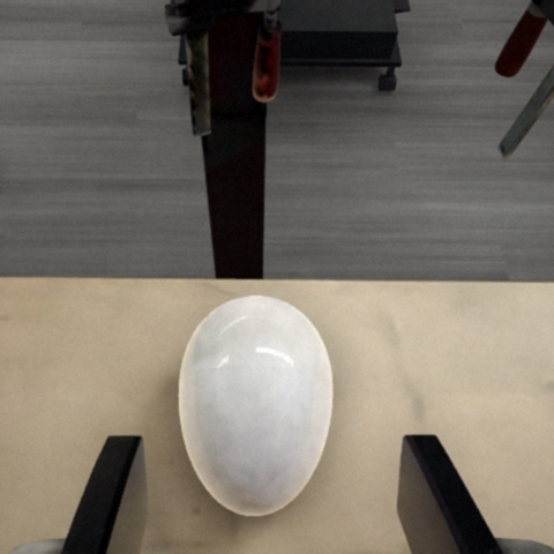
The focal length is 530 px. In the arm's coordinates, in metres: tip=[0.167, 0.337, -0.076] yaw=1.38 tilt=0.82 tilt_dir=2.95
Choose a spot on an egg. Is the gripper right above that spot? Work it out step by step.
Egg: pixel (257, 411)
Where the gripper would land: (269, 470)
Gap right in the picture ≈ -0.003 m
Gap up in the picture ≈ 0.013 m
Picture right, in the arm's axes = (cos(yaw), sin(yaw)) = (cos(1.38), sin(1.38)) = (0.190, 0.982)
Picture up, in the arm's axes = (-sin(yaw), cos(yaw)) = (-0.982, 0.190)
Move = gap right × picture right + gap up × picture up = -0.003 × (0.190, 0.982) + 0.013 × (-0.982, 0.190) = (-0.013, 0.000) m
New position = tip + move = (0.167, 0.337) + (-0.013, 0.000) = (0.154, 0.337) m
Length of the move = √((-0.013)² + 0.000²) = 0.013 m
Lined up (within 0.02 m)? 0.013 < 0.02, so yes
